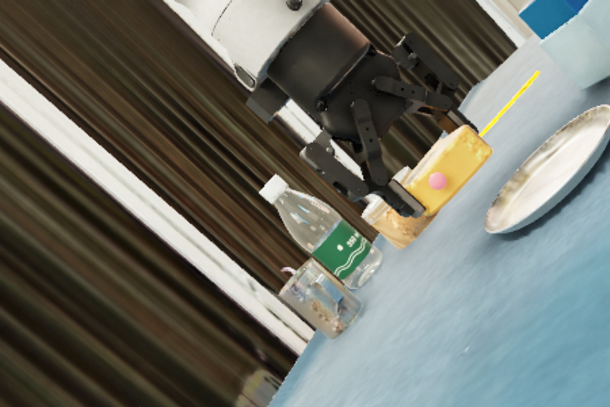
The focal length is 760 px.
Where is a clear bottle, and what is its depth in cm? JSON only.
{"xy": [320, 217], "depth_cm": 92.2}
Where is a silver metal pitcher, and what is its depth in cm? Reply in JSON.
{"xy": [313, 281], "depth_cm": 81.3}
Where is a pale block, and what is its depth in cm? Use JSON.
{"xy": [605, 41], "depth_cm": 68.9}
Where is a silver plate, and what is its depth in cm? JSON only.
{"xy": [533, 175], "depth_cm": 66.6}
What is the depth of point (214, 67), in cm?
134.7
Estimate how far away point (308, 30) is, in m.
0.56
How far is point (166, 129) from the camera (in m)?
1.14
